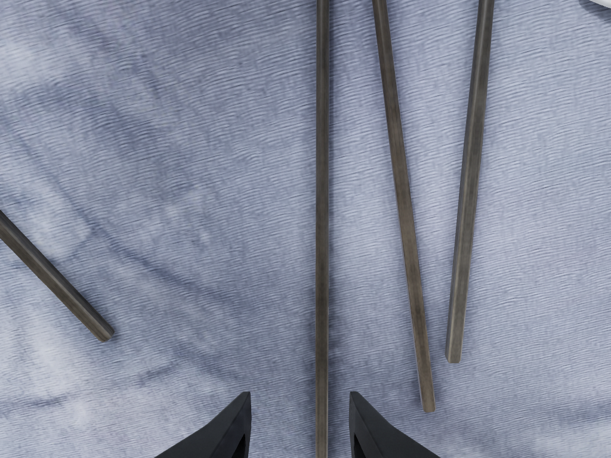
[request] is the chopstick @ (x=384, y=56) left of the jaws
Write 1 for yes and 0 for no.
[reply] 0
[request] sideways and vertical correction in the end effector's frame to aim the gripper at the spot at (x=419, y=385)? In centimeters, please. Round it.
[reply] right: 6 cm, down: 2 cm
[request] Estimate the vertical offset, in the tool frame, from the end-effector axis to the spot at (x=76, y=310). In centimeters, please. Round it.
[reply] up: 2 cm
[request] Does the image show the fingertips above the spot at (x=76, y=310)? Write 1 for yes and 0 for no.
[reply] 0
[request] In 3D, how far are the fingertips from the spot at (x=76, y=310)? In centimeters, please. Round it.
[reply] approximately 11 cm
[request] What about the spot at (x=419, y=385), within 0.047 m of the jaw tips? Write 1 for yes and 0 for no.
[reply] 0
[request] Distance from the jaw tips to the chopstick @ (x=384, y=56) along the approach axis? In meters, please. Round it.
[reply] approximately 0.04 m
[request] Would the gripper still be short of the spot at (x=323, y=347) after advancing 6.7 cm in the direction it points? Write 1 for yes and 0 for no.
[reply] 0
